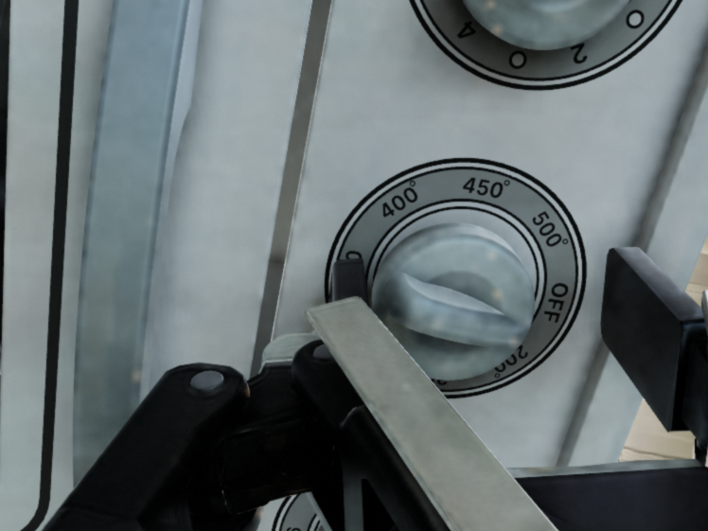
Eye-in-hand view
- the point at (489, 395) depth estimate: 18.7 centimeters.
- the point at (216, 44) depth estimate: 15.2 centimeters.
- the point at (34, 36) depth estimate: 15.0 centimeters.
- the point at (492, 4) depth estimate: 14.3 centimeters.
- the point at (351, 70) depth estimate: 15.6 centimeters.
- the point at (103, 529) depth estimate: 8.8 centimeters.
